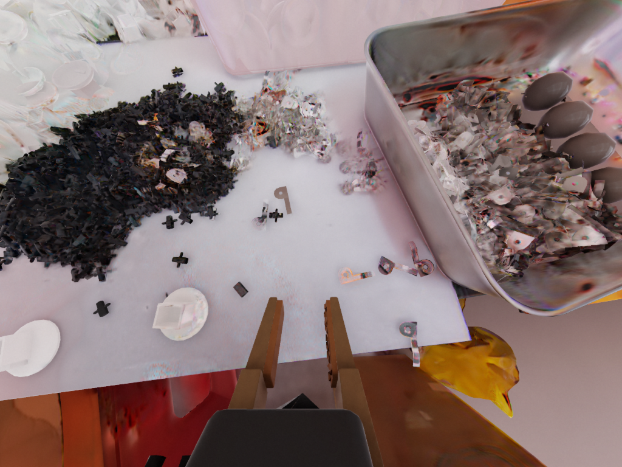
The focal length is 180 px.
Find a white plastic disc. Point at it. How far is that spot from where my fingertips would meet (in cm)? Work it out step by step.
Where the fingertips would meet: pixel (303, 307), depth ~ 10.2 cm
White plastic disc: pixel (20, 348), depth ~ 11.1 cm
Forward = object depth - fingertip depth = 11.1 - 10.2 = 0.9 cm
Right of the fingertips ~ -17.3 cm
Down from the fingertips ~ 2.9 cm
Straight-line distance = sqrt(forward**2 + right**2 + down**2) = sqrt(0.9**2 + (-17.3)**2 + 2.9**2) = 17.6 cm
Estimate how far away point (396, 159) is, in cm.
13.5
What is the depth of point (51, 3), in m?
0.169
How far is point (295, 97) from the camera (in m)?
0.160
